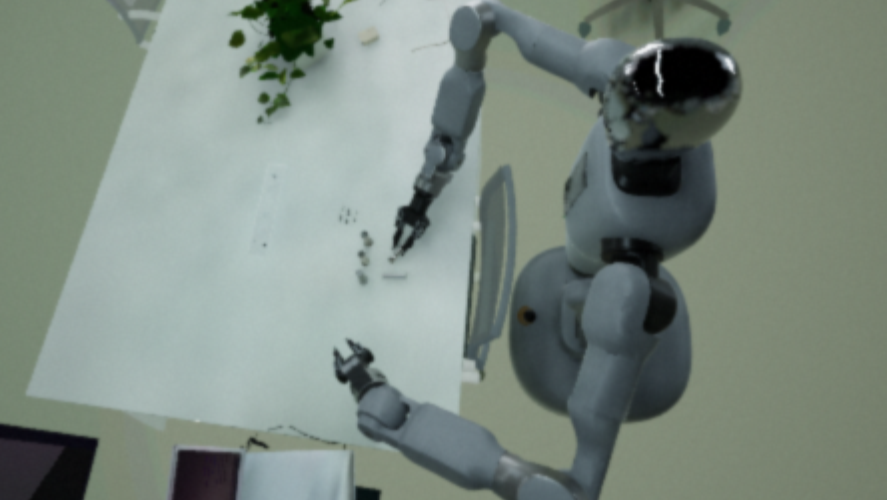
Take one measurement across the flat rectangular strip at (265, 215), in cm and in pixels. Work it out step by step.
True size ≈ 29.0 cm
Edge pixels: (256, 255), (277, 164)
Size in pixels = √((277 − 256)² + (255 − 164)²) = 93 px
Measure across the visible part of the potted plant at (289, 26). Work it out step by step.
True size ≈ 29.2 cm
Edge pixels: (253, 1), (327, 53)
Size in pixels = √((327 − 253)² + (53 − 1)²) = 90 px
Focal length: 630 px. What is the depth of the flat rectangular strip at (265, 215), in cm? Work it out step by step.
Depth = focal length × true size / size in pixels = 630 × 29.0 / 93 = 196.5 cm
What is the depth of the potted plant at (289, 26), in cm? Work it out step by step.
Depth = focal length × true size / size in pixels = 630 × 29.2 / 90 = 204.4 cm
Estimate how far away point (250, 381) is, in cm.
163.2
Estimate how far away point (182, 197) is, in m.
1.913
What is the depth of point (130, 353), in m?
1.717
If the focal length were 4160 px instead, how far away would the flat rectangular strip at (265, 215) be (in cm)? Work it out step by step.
Depth = focal length × true size / size in pixels = 4160 × 29.0 / 93 = 1297.2 cm
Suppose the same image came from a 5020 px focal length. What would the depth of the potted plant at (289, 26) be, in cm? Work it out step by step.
Depth = focal length × true size / size in pixels = 5020 × 29.2 / 90 = 1628.7 cm
